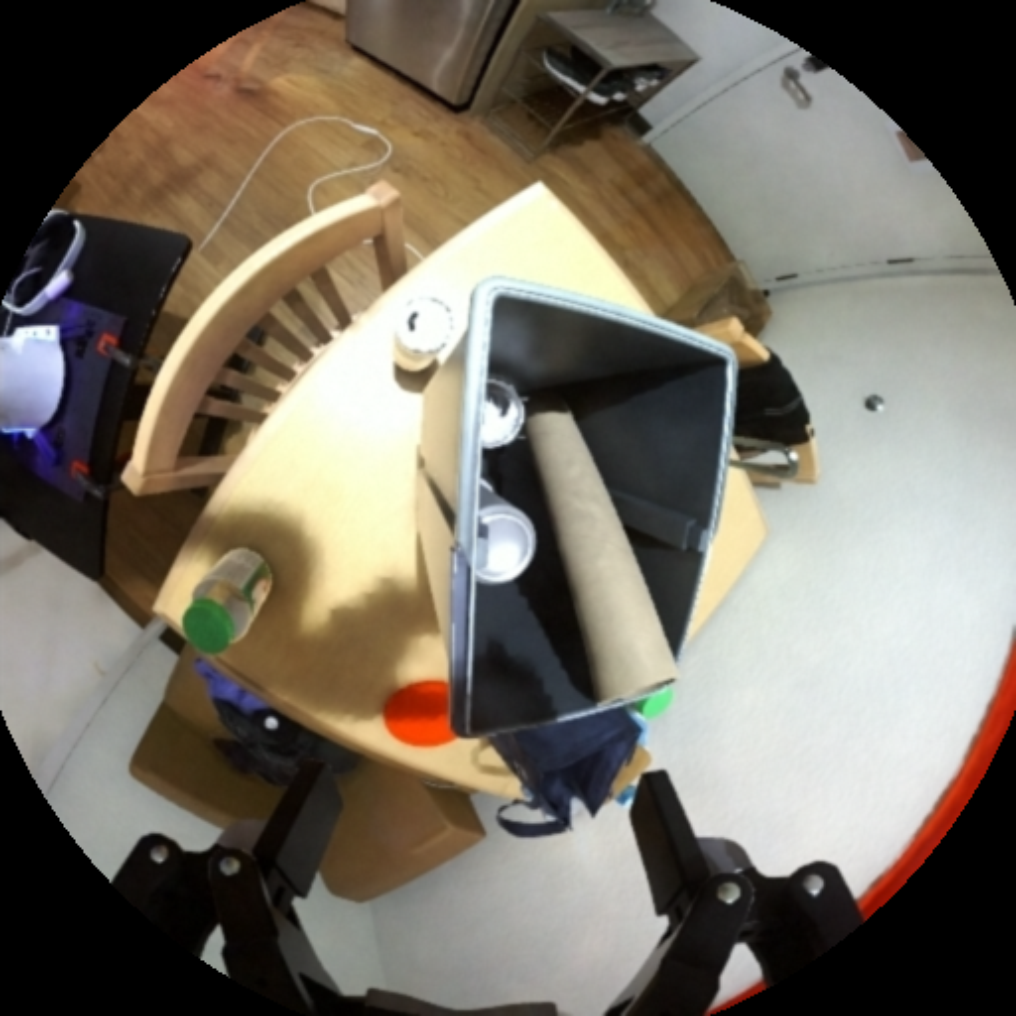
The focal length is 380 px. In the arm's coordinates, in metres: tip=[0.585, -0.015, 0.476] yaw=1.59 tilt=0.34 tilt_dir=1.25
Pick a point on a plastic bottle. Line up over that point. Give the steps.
Plastic bottle: pixel (243, 600)
Spot straight below the gripper: (401, 495)
Error right in the picture ≈ -0.199 m
Error up in the picture ≈ -0.080 m
Picture right, in the arm's axes = (cos(yaw), sin(yaw)) = (cos(1.59), sin(1.59)) = (-0.019, 1.000)
Picture up, in the arm's axes = (-sin(yaw), cos(yaw)) = (-1.000, -0.019)
Move = error right × picture right + error up × picture up = -0.199 × (-0.019, 1.000) + (-0.080) × (-1.000, -0.019) = (0.084, -0.197) m
New position = tip + move = (0.585, -0.015) + (0.084, -0.197) = (0.669, -0.212) m
Length of the move = √(0.084² + (-0.197)²) = 0.214 m
Lined up already (within 0.02 m)? 0.214 ≥ 0.02, so no
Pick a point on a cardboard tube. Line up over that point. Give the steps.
Cardboard tube: pixel (592, 572)
Spot straight below the gripper: (401, 495)
Error right in the picture ≈ 0.093 m
Error up in the picture ≈ 0.011 m (measured in the arm's xy plane; from this camera angle, the point appears below the landing spot)
Picture right, in the arm's axes = (cos(yaw), sin(yaw)) = (cos(1.59), sin(1.59)) = (-0.019, 1.000)
Picture up, in the arm's axes = (-sin(yaw), cos(yaw)) = (-1.000, -0.019)
Move = error right × picture right + error up × picture up = 0.093 × (-0.019, 1.000) + 0.011 × (-1.000, -0.019) = (-0.013, 0.093) m
New position = tip + move = (0.585, -0.015) + (-0.013, 0.093) = (0.572, 0.078) m
Length of the move = √((-0.013)² + 0.093²) = 0.094 m
Lined up already (within 0.02 m)? 0.094 ≥ 0.02, so no
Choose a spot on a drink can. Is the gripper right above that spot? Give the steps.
Drink can: pixel (425, 320)
Spot straight below the gripper: (401, 495)
Error right in the picture ≈ 0.021 m
Error up in the picture ≈ 0.192 m
Picture right, in the arm's axes = (cos(yaw), sin(yaw)) = (cos(1.59), sin(1.59)) = (-0.019, 1.000)
Picture up, in the arm's axes = (-sin(yaw), cos(yaw)) = (-1.000, -0.019)
Move = error right × picture right + error up × picture up = 0.021 × (-0.019, 1.000) + 0.192 × (-1.000, -0.019) = (-0.192, 0.017) m
New position = tip + move = (0.585, -0.015) + (-0.192, 0.017) = (0.393, 0.002) m
Length of the move = √((-0.192)² + 0.017²) = 0.193 m
Lined up (within 0.02 m)? 0.193 ≥ 0.02, so no
